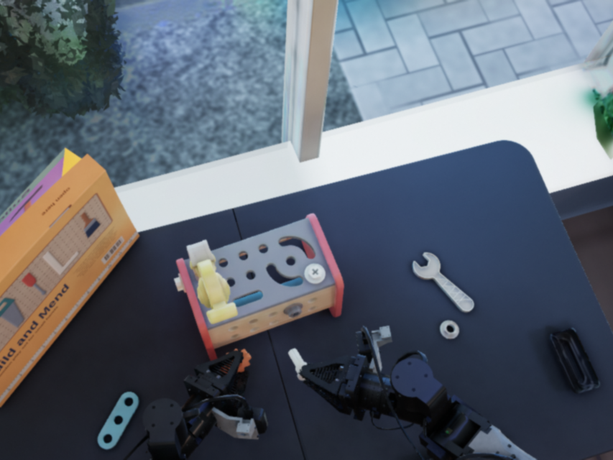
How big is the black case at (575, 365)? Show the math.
Physical size ≈ 10.8 cm
Edges: (560, 331), (587, 390)
Size in the image = √((587 - 560)² + (390 - 331)²) = 65 px
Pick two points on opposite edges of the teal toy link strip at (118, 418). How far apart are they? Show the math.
Physical size ≈ 10.3 cm
Edges: (102, 447), (134, 393)
Size in the image = √((134 - 102)² + (447 - 393)²) = 63 px
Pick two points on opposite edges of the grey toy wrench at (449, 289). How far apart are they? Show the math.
Physical size ≈ 11.1 cm
Edges: (426, 266), (470, 310)
Size in the image = √((470 - 426)² + (310 - 266)²) = 62 px
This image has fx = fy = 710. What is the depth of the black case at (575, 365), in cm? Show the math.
Distance from the camera = focal length × physical size / size in the image = 710 × 10.8 / 65 = 118.0 cm
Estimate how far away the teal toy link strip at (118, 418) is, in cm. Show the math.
Distance from the camera = focal length × physical size / size in the image = 710 × 10.3 / 63 = 116.1 cm
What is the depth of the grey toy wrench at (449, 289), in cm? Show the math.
Distance from the camera = focal length × physical size / size in the image = 710 × 11.1 / 62 = 127.1 cm
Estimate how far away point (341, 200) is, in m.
1.375
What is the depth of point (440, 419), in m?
1.016
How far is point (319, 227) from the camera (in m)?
1.182
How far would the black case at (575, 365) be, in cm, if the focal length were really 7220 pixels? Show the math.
Distance from the camera = focal length × physical size / size in the image = 7220 × 10.8 / 65 = 1199.6 cm
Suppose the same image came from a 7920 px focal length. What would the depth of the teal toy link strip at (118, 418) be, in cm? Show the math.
Distance from the camera = focal length × physical size / size in the image = 7920 × 10.3 / 63 = 1294.9 cm
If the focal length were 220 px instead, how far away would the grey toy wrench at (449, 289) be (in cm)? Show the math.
Distance from the camera = focal length × physical size / size in the image = 220 × 11.1 / 62 = 39.4 cm
